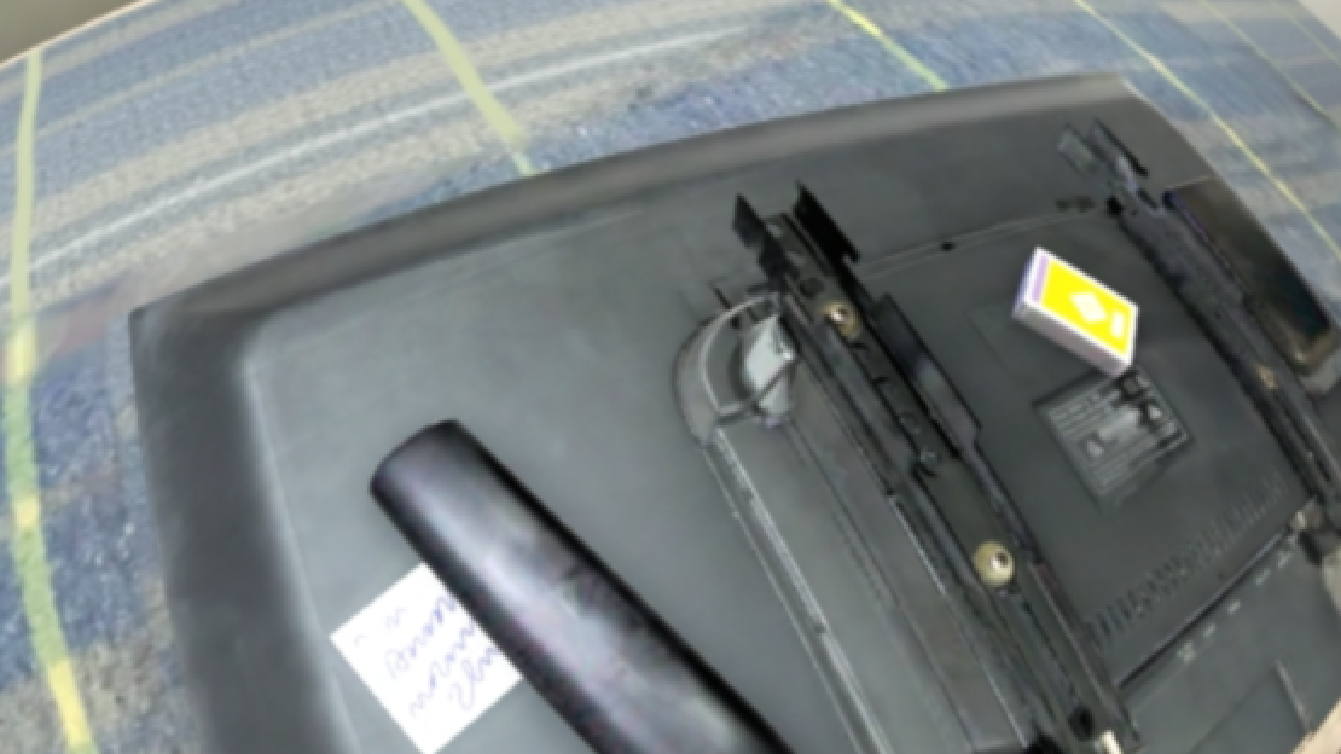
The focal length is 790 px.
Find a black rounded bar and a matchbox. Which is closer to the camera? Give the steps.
Black rounded bar: at (607, 631), depth: about 23.6 cm
Matchbox: at (1107, 317), depth: about 27.0 cm
Comparison: 23.6 < 27.0
Answer: black rounded bar
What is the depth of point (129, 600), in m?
0.303
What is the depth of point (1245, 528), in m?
0.239
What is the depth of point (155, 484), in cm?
30.7
